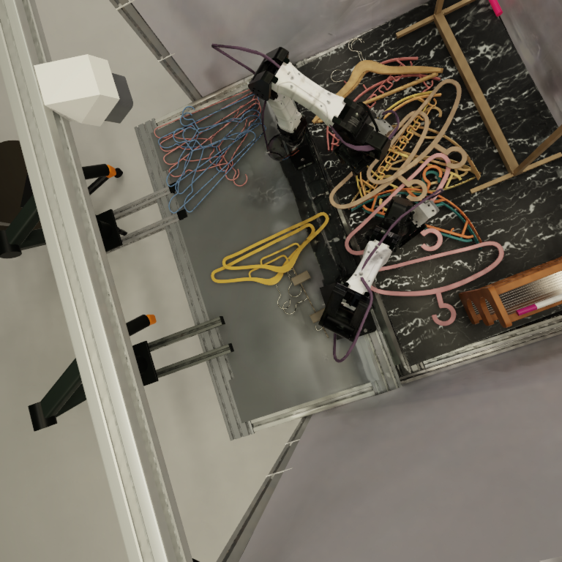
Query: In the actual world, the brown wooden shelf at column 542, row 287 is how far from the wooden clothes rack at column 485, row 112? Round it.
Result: roughly 0.6 metres
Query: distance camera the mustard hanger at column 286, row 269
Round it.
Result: roughly 1.4 metres
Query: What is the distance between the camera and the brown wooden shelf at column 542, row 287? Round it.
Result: roughly 0.9 metres
